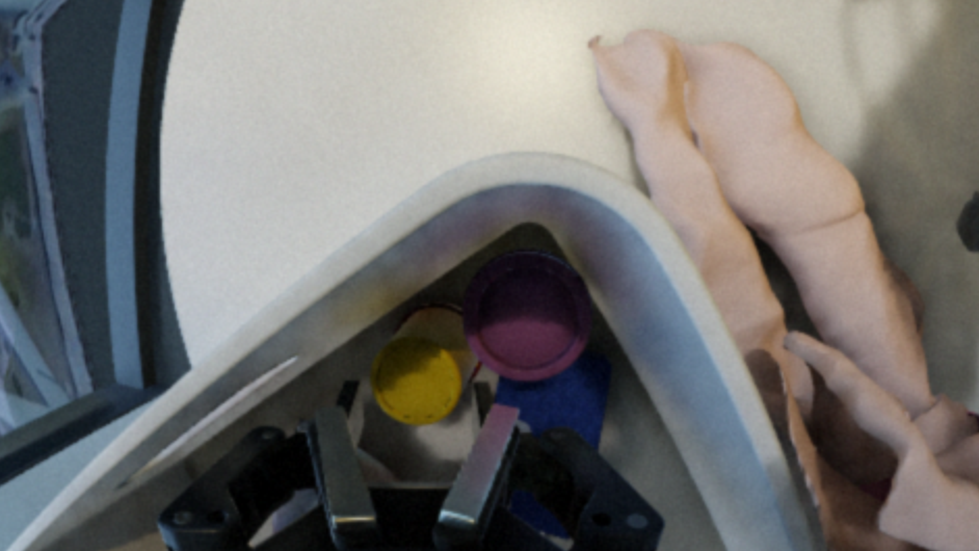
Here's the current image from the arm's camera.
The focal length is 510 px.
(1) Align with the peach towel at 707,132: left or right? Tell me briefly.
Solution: Looks like right.
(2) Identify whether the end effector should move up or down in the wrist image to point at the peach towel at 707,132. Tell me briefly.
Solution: In the picture, up.
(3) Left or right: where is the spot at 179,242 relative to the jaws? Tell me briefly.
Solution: Should be left.
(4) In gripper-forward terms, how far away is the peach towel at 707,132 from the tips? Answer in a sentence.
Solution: The peach towel at 707,132 is 0.012 m ahead.
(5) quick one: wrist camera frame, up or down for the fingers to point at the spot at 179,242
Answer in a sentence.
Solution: Shift up, then it points at the spot at 179,242.
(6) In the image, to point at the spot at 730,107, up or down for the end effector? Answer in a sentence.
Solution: Move up in the image.
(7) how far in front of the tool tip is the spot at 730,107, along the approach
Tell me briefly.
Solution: Something like 0.010 m.
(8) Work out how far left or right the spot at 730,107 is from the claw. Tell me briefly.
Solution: Roughly 0.140 m to the right.
